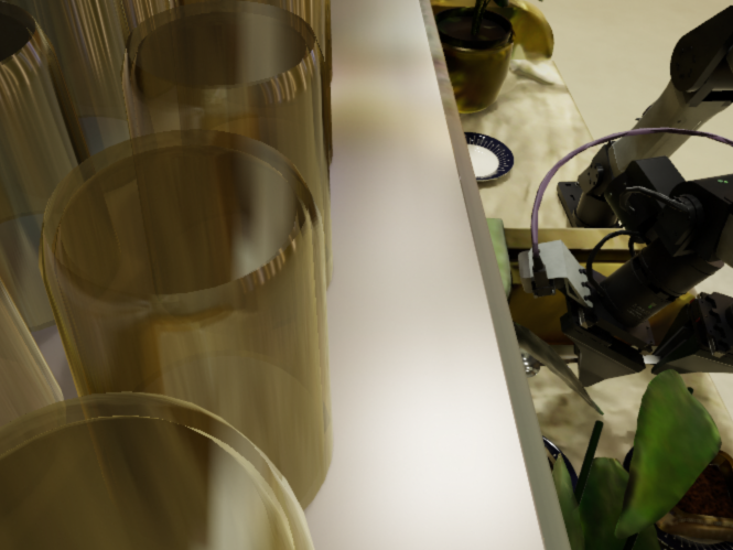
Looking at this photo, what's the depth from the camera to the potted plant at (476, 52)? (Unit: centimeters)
124.7
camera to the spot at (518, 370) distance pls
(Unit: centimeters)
22.2
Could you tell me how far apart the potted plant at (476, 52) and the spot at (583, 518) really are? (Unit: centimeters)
106.1
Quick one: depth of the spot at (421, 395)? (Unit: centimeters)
21.0
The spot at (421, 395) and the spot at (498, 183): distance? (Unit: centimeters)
103.0
